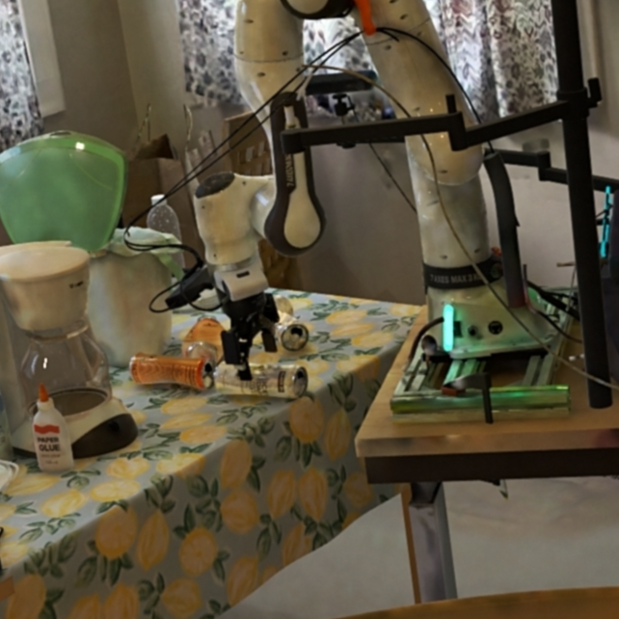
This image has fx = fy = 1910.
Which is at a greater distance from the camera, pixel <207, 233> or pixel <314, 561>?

Pixel <314, 561>.

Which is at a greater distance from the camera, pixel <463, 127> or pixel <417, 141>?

Pixel <417, 141>.

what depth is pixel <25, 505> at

2.95 metres.

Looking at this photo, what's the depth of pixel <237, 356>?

3.14 metres.

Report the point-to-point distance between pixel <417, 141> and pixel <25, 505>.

0.82 metres.

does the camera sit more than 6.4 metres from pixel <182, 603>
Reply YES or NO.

NO.

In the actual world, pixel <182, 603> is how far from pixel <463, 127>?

0.98 metres.

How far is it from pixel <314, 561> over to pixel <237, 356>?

1.31 metres.

